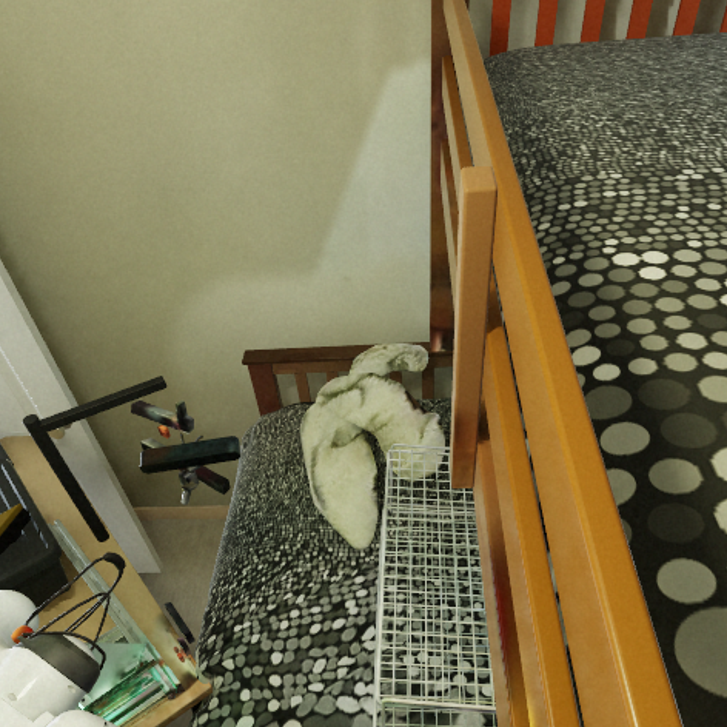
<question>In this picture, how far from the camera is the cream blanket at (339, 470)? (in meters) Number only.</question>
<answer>1.7</answer>
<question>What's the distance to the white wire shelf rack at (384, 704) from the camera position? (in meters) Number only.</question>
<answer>0.9</answer>
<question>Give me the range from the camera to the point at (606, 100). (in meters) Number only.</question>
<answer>1.2</answer>
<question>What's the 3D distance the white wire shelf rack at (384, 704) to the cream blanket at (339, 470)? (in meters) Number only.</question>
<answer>0.8</answer>
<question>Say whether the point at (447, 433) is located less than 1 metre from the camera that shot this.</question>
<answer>Nope.</answer>
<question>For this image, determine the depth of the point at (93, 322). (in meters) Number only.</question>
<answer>2.1</answer>
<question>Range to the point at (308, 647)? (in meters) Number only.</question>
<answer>1.3</answer>
